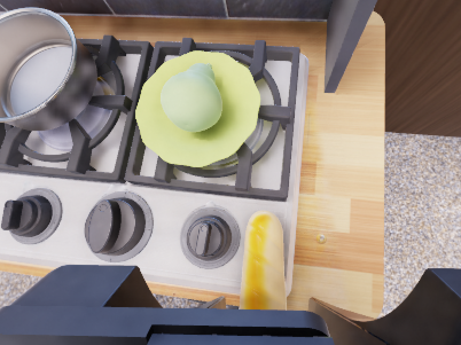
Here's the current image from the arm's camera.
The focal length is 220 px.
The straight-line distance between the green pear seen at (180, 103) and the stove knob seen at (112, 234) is 11.1 cm.
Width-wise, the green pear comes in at 3.8 cm.
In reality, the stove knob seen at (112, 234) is 4.7 cm wide.
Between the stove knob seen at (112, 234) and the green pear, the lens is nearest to the green pear.
